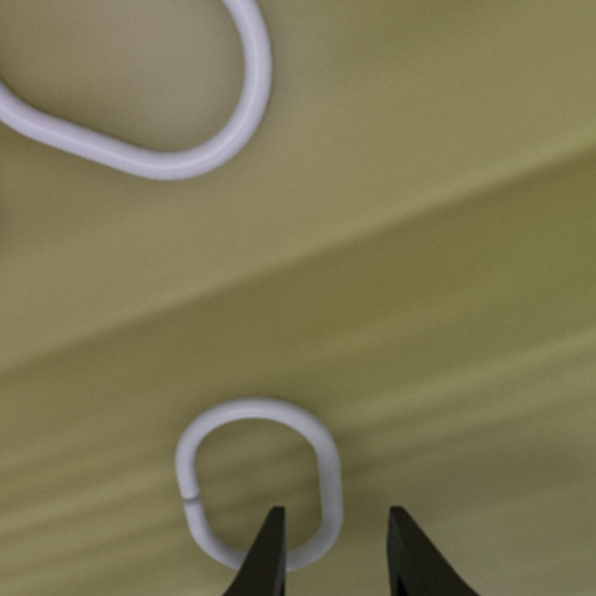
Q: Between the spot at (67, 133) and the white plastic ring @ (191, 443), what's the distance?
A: 2.8 inches.
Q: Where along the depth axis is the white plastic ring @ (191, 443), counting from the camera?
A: 5.1 inches.
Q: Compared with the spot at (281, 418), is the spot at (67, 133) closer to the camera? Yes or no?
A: Yes.
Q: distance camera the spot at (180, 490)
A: 5.4 inches.
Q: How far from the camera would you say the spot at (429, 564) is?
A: 4.2 inches.
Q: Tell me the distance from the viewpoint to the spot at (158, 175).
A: 4.1 inches.
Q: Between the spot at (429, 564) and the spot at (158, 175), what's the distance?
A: 3.5 inches.
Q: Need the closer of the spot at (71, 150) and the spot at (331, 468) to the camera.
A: The spot at (71, 150).
